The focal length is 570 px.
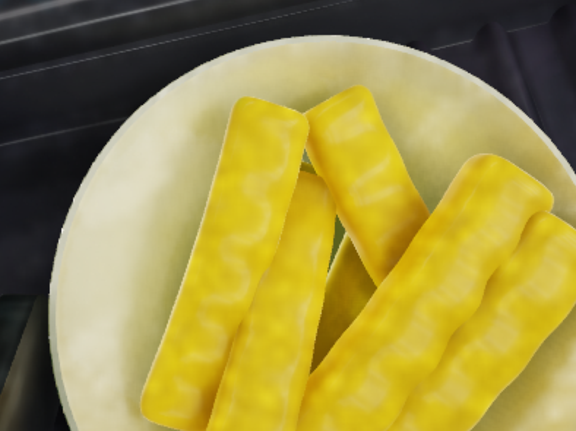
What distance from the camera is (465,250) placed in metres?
0.08

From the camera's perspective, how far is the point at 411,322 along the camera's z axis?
0.08 metres

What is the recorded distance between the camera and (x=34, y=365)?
77 millimetres

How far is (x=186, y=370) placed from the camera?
3.41 inches

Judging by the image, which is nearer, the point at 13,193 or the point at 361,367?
the point at 361,367

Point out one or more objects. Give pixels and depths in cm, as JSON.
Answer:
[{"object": "toy chip", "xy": [266, 352], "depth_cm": 8.5}]

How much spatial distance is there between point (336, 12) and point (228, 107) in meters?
0.03

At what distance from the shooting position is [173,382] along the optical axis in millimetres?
87

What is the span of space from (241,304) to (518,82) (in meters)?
0.08

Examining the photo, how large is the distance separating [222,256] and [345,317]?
27mm

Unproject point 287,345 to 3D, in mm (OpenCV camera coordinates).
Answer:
(0, 19, 86)

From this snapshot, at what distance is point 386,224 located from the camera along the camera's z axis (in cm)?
9.1

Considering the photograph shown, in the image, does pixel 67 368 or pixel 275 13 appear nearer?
pixel 67 368

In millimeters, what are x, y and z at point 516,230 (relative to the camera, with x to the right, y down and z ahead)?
(31, 2, 83)

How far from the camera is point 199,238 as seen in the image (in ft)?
0.28

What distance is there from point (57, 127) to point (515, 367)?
0.10 meters

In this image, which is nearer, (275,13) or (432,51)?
(275,13)

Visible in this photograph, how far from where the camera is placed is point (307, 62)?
0.302 ft
